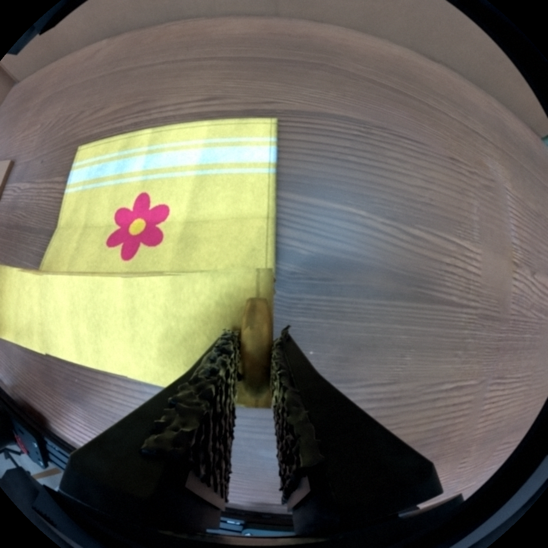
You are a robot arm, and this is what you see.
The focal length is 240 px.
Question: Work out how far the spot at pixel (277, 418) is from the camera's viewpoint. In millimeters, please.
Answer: 74 millimeters.

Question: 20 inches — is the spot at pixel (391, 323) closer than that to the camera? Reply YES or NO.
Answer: YES.

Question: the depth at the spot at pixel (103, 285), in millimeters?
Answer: 123 millimeters.

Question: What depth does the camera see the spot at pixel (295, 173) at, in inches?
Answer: 8.5 inches.

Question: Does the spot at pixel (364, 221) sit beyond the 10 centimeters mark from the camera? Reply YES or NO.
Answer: YES.

